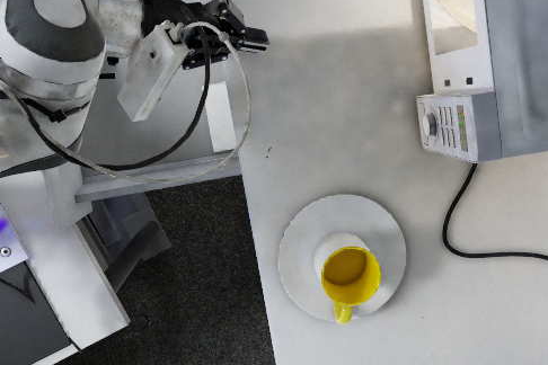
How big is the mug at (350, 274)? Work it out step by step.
True span ≈ 8.5 cm
Endpoints: (322, 286), (378, 263)
Span in the image = sqrt((378 - 322)^2 + (286 - 263)^2) = 61 px
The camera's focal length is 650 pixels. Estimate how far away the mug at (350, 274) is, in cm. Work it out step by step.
Depth = focal length * true span / span in the image = 650 * 8.5 / 61 = 90.6 cm
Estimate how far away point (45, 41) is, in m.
0.58
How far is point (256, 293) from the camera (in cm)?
185.7
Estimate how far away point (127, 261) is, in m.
1.30
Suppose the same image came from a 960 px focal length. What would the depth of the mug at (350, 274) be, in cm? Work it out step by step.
Depth = focal length * true span / span in the image = 960 * 8.5 / 61 = 133.8 cm
